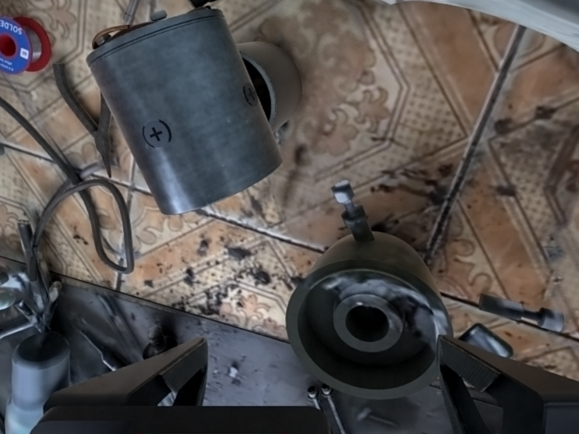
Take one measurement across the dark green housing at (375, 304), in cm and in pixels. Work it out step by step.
True size ≈ 13.7 cm
Edge pixels: (343, 392), (400, 239)
Apparent size = √((400 - 343)² + (392 - 239)²) = 163 px
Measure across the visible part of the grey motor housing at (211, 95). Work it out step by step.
True size ≈ 10.0 cm
Edge pixels: (174, 16), (254, 184)
Apparent size = √((254 - 174)² + (184 - 16)²) = 186 px
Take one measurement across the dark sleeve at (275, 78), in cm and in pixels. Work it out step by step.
True size ≈ 6.7 cm
Edge pixels: (261, 42), (291, 116)
Apparent size = √((291 - 261)² + (116 - 42)²) = 80 px
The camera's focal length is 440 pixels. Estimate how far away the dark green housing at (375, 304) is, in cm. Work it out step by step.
Distance from the camera = focal length × true size / apparent size = 440 × 13.7 / 163 = 37.0 cm
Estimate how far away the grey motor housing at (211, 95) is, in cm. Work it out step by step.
Distance from the camera = focal length × true size / apparent size = 440 × 10.0 / 186 = 23.7 cm
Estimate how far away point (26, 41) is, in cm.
40.2
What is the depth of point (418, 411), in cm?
46.3
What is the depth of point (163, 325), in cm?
50.0
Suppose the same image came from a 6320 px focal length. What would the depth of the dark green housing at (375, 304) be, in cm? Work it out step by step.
Distance from the camera = focal length × true size / apparent size = 6320 × 13.7 / 163 = 531.2 cm
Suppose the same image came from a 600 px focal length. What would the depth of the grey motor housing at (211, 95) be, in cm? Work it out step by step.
Distance from the camera = focal length × true size / apparent size = 600 × 10.0 / 186 = 32.3 cm
